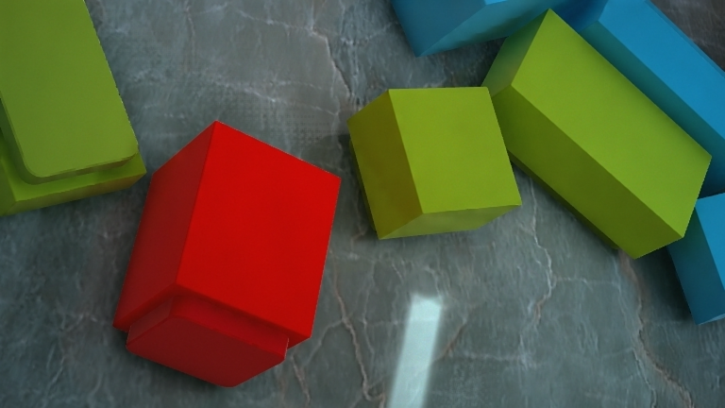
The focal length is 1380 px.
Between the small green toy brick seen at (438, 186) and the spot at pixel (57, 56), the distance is 3.7 inches.
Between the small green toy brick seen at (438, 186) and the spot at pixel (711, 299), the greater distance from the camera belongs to the spot at pixel (711, 299).
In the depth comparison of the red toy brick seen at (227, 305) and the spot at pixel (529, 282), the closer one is the red toy brick seen at (227, 305).
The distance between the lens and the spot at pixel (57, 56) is 11.6 inches.
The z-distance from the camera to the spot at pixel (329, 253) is 13.1 inches.
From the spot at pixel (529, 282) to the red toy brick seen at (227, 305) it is 4.5 inches.
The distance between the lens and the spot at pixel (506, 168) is 13.4 inches.
